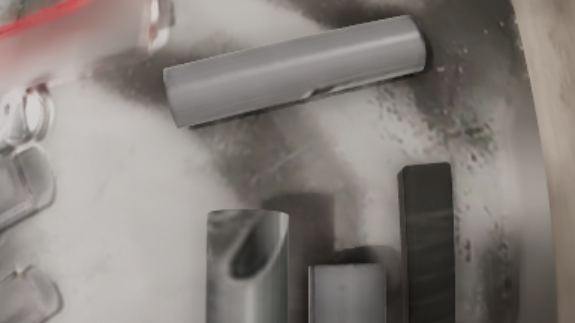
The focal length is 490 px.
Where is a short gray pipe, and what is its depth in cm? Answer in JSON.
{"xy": [291, 80], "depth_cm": 16.5}
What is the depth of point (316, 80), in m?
0.166
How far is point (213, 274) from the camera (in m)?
0.123
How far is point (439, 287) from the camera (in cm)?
14.9
